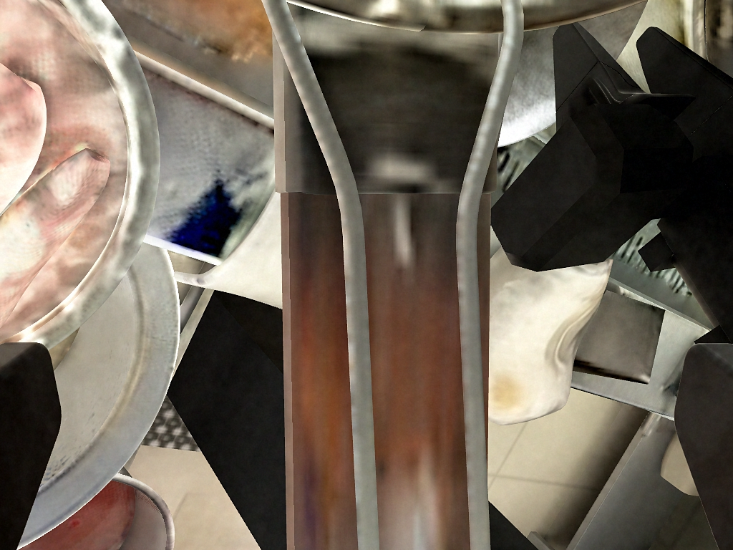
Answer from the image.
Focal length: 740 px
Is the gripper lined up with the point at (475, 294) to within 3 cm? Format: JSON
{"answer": true}
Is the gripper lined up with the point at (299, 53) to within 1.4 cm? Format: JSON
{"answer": false}
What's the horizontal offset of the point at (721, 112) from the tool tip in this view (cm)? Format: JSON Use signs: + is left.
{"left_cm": -15}
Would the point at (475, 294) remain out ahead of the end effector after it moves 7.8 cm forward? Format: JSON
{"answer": false}
